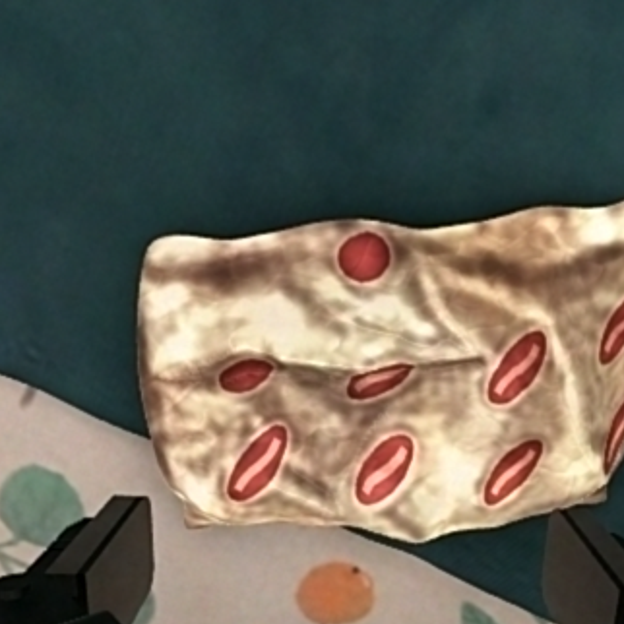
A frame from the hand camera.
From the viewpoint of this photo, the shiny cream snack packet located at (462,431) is 194 mm away.
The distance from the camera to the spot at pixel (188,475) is 203 mm.
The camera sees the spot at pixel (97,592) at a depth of 109 mm.
